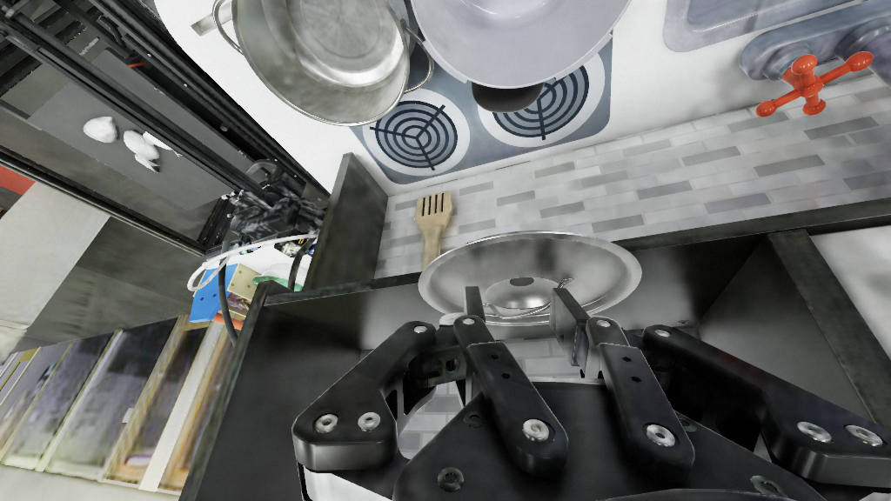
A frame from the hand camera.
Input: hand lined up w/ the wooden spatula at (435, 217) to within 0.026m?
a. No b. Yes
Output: a.
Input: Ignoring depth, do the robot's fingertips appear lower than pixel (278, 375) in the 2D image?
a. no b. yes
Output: a.
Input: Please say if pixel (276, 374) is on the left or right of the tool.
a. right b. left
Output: b.
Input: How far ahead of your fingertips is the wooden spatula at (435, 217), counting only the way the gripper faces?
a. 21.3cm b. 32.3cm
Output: a.
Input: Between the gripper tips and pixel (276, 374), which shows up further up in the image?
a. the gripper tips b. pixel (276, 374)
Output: a.
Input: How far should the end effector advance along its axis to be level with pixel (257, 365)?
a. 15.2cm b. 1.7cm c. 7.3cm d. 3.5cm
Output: d.
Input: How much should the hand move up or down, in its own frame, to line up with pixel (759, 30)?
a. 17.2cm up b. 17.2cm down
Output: a.
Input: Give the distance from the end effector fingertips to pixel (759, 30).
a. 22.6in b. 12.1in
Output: b.
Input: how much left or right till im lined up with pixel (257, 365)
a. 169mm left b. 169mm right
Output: a.
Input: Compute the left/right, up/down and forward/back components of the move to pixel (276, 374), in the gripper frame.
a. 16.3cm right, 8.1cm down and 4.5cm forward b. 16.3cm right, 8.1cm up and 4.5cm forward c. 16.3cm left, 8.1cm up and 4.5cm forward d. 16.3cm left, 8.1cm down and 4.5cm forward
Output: d.
